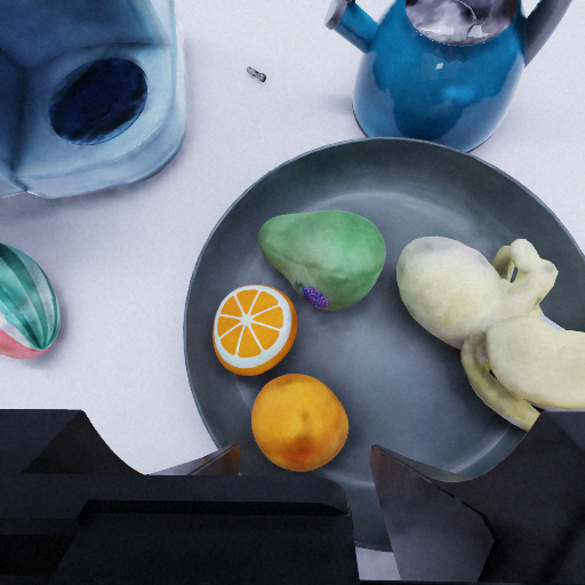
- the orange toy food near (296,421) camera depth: 169 millimetres
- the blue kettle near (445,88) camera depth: 204 millimetres
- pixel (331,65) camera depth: 288 millimetres
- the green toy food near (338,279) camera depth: 180 millimetres
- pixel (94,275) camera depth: 264 millimetres
